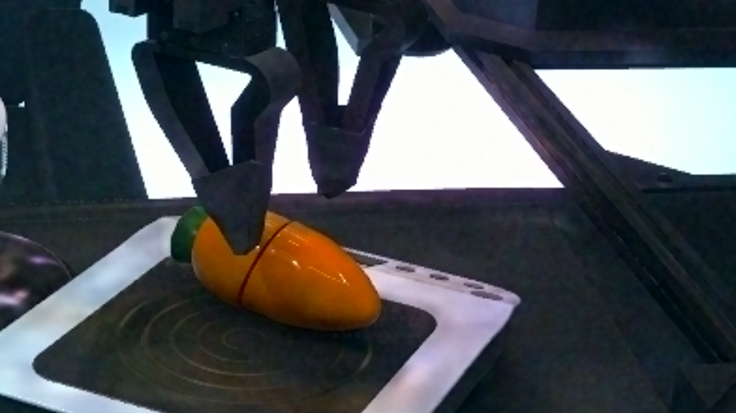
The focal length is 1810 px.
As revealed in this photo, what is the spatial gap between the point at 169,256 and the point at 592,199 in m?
0.240

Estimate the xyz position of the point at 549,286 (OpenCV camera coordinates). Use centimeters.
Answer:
(7.9, 3.5, 78.2)

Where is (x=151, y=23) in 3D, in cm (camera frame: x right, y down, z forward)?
(-7.0, -5.9, 58.7)

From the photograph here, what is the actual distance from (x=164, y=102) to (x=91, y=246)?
0.671ft

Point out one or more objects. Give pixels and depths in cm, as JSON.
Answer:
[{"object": "orange carrot", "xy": [308, 263], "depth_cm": 63.9}]

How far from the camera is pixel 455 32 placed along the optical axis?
1.006 m

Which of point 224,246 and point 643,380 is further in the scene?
point 643,380

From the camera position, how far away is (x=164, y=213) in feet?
2.708

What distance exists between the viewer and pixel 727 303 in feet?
2.419

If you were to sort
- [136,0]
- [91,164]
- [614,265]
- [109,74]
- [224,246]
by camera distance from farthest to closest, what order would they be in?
[109,74] > [91,164] > [614,265] > [224,246] > [136,0]

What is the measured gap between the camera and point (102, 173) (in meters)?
1.182

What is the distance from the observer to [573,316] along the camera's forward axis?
0.758 m

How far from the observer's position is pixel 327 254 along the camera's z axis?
64.2 centimetres

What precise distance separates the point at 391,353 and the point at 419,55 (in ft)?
1.404

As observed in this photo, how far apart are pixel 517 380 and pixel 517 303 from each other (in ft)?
0.106

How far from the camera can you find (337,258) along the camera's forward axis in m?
0.642

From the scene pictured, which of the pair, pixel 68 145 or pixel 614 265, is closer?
pixel 614 265

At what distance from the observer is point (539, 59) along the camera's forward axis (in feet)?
3.236
